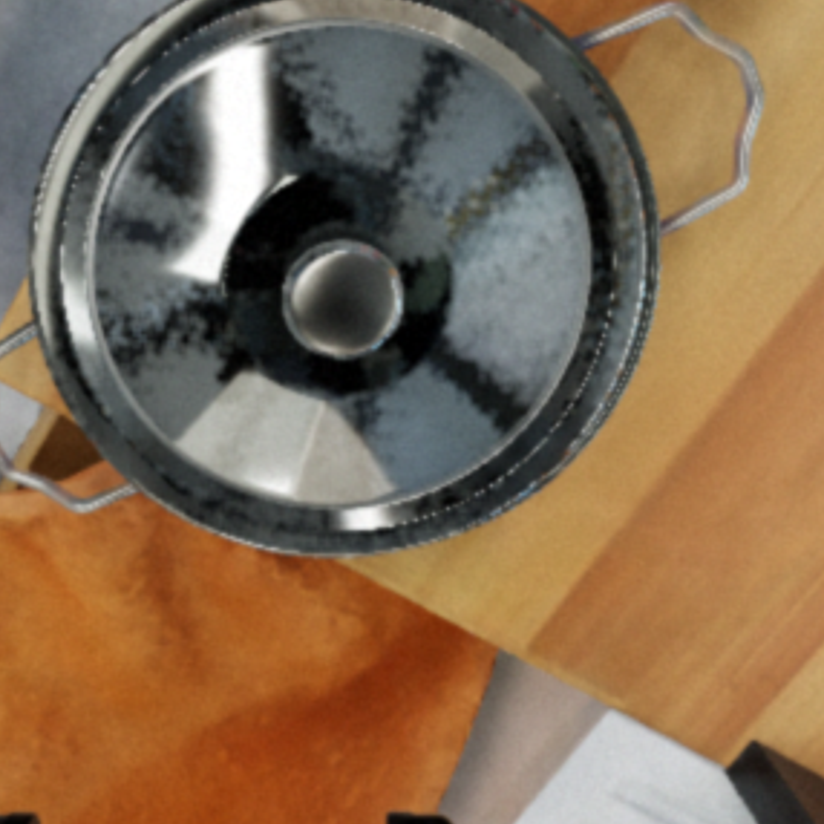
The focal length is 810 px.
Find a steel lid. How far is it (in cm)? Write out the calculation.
Location: (384, 214)
Edges: (26, 256), (644, 256)
Size in pixels = 644 - 26 = 618 px
Physical size ≈ 9.8 cm
Depth = focal length * physical size / size in pixels = 810 * 9.8 / 618 = 12.8 cm
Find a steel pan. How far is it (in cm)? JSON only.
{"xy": [632, 361], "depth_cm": 13.7}
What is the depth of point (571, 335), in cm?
13.6
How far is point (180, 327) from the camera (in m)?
0.132
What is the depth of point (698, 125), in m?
0.158
